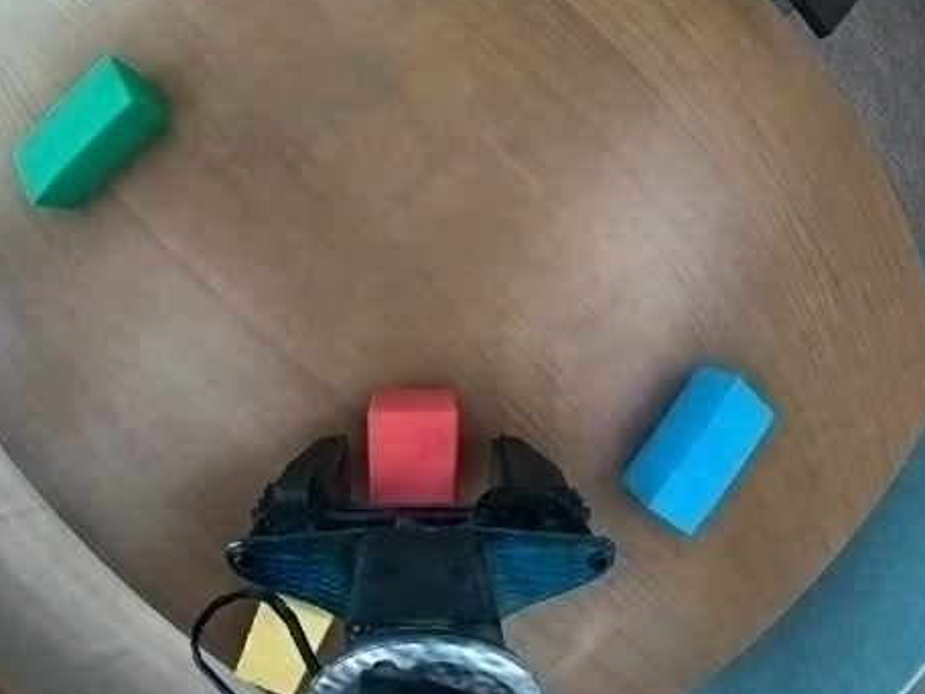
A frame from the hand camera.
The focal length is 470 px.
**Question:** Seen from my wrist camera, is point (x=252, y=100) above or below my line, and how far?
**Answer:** 142mm up.

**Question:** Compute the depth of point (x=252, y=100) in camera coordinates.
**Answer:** ~157mm.

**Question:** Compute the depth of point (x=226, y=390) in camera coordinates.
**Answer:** ~178mm.

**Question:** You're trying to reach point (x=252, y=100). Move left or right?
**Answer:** Left.

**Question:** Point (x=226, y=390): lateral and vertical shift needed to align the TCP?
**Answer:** 78mm to the left, 25mm up.

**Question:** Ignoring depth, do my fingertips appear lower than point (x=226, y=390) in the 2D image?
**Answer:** Yes.

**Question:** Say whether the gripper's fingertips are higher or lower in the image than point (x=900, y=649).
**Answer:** Higher.

